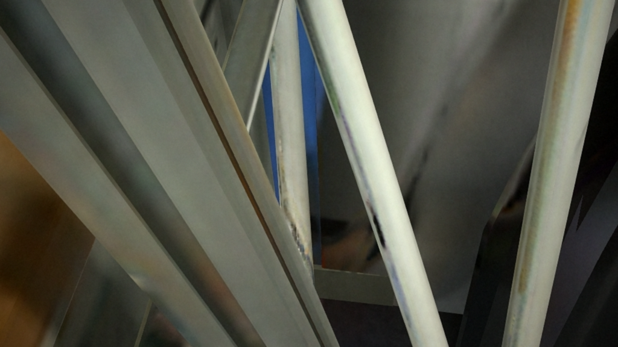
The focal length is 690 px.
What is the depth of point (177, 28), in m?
0.152
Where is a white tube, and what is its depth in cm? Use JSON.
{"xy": [544, 194], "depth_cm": 51.9}
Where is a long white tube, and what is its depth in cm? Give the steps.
Position in the image: (402, 242)
Edge pixels: (355, 178), (392, 166)
Apparent span = √((392 - 355)² + (178 - 166)²) = 39 px
Actual span ≈ 3.2 cm
Distance = focal length · actual span / apparent span = 690 · 3.2 / 39 = 56.6 cm
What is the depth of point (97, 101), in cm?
15.1
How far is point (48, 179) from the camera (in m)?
0.154
